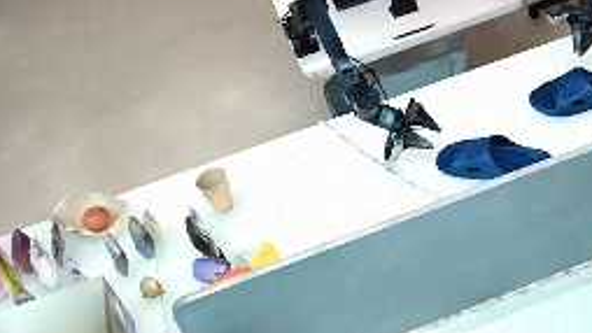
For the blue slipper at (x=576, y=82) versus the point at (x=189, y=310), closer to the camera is the point at (x=189, y=310).
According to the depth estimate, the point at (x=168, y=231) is 2.13 m from the camera.
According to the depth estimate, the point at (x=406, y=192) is 2.02 m from the camera.
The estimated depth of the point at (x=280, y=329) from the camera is 1.63 m.
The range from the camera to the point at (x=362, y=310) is 1.66 m.
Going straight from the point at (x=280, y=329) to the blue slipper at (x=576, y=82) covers 0.96 m.
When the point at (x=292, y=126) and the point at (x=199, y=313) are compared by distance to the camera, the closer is the point at (x=199, y=313).
